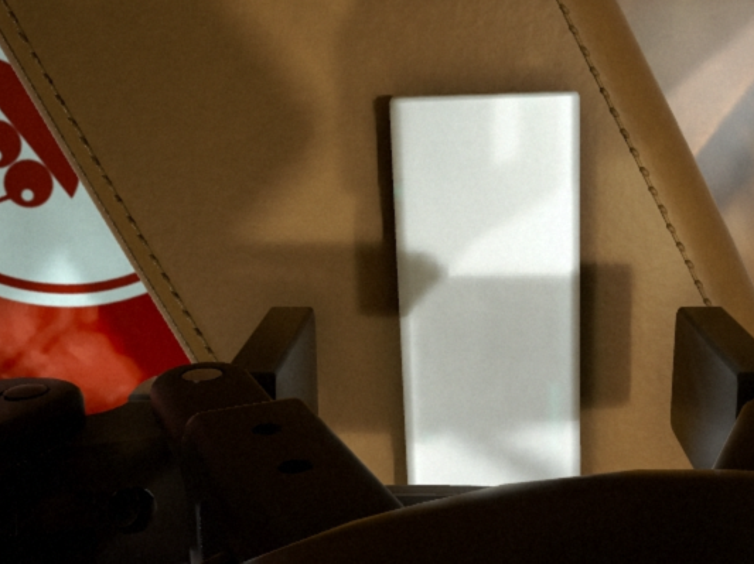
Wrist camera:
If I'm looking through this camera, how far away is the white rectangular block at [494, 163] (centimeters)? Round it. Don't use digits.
Seventeen centimetres.
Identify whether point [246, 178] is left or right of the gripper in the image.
Left.
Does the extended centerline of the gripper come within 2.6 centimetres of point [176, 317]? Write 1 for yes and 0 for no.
0
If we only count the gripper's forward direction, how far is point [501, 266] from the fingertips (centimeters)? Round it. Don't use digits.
One centimetre.
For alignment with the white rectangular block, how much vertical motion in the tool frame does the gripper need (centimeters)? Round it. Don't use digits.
Three centimetres up.
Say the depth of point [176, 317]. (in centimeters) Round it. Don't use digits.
Nineteen centimetres.
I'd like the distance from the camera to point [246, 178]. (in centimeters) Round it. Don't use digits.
Eighteen centimetres.
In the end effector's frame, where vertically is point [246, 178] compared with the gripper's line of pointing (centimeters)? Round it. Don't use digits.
Three centimetres up.
